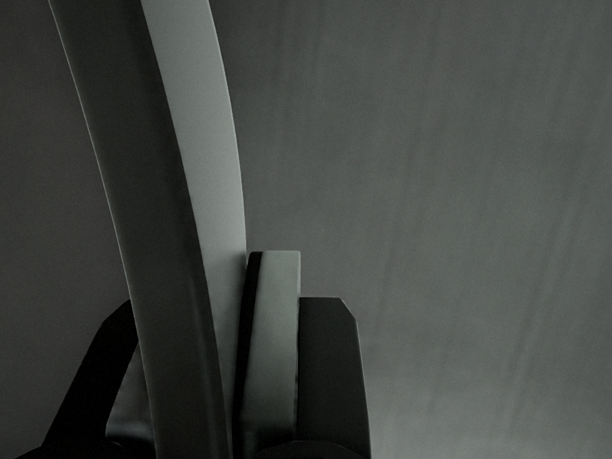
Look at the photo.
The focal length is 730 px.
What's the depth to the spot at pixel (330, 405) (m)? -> About 0.072 meters.
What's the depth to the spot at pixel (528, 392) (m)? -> About 0.163 meters.
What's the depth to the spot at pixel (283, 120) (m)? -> About 0.163 meters.
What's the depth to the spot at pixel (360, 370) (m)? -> About 0.077 meters.
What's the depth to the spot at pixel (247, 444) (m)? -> About 0.064 meters.
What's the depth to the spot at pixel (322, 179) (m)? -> About 0.164 meters.
